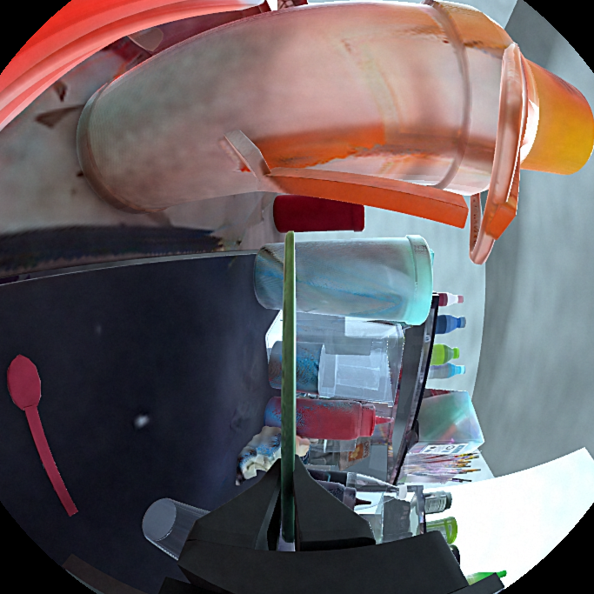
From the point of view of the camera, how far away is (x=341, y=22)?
0.060m

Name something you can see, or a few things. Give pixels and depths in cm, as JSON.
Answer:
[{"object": "iridescent box", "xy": [448, 417], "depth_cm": 50.9}, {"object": "green box lid", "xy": [288, 377], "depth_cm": 10.7}, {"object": "mint-lidded container", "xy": [343, 282], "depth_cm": 29.2}, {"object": "orange jug", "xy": [433, 83], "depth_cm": 6.6}, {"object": "blue drink bottle", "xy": [447, 322], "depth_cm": 59.5}]

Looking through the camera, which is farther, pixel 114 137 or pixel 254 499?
pixel 114 137

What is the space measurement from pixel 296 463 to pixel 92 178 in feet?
0.709

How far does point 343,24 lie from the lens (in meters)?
0.061

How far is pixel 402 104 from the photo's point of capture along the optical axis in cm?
7.8

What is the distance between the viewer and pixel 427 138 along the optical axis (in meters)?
0.088

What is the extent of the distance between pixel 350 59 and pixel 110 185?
16.6cm

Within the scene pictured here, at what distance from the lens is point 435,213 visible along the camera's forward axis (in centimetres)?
7.8

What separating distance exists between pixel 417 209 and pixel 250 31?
0.114 metres

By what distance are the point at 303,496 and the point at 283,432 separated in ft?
0.108

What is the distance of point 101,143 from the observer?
0.105 meters

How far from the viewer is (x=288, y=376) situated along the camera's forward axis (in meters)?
0.107

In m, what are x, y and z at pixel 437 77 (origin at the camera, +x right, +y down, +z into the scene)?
(0.059, -0.090, 0.064)

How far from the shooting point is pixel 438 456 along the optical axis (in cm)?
53.4

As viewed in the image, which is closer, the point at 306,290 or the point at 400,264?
the point at 400,264

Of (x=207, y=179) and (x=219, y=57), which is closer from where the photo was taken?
(x=219, y=57)

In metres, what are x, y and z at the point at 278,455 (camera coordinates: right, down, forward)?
(-0.025, 0.218, 0.300)
